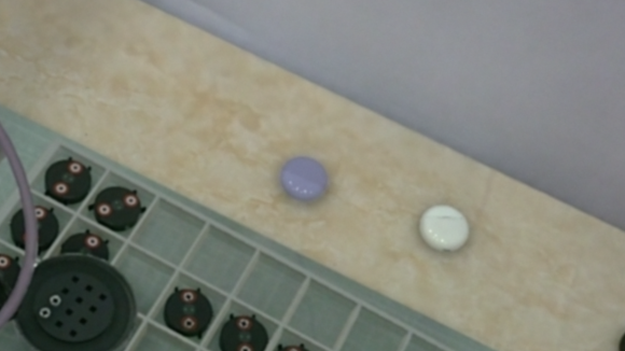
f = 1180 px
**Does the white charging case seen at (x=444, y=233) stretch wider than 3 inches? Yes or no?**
no

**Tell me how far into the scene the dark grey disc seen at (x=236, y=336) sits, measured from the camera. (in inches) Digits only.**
42.6

